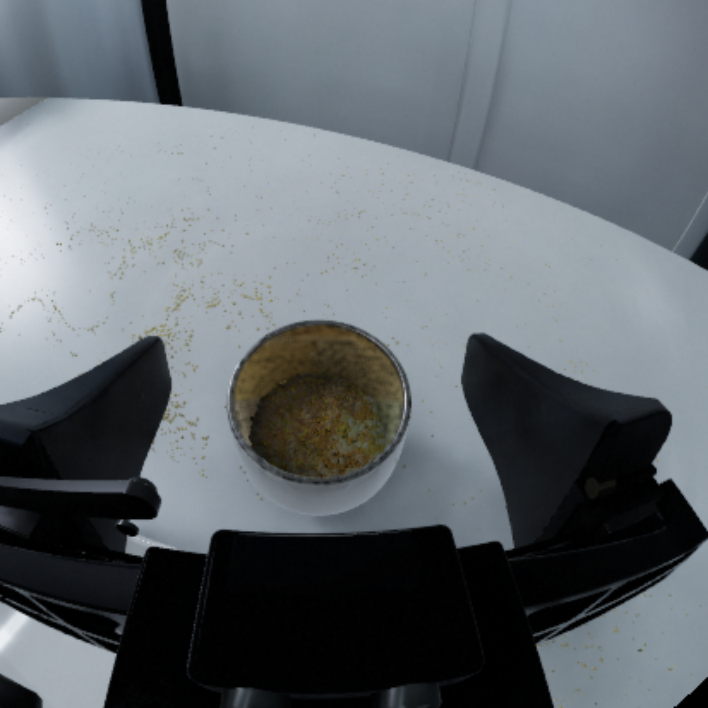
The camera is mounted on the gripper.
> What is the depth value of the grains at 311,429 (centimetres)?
Roughly 16.8 cm.
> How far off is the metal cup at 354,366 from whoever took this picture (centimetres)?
17.6 cm from the camera.
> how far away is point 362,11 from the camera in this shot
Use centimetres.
Depth: 55.0 cm.
